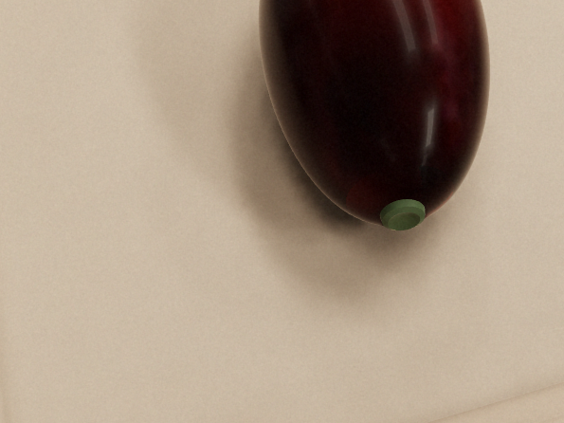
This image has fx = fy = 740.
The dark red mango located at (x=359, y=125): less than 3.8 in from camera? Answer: No.
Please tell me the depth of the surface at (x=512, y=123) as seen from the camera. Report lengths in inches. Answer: Approx. 9.9 in.
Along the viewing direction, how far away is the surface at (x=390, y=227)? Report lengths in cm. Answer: Approx. 19.7 cm.
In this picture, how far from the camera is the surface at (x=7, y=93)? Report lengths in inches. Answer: Approx. 10.0 in.
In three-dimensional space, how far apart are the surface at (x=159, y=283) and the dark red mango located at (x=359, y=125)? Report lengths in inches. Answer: Approx. 2.9 in.
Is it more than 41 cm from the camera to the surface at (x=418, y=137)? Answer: No.
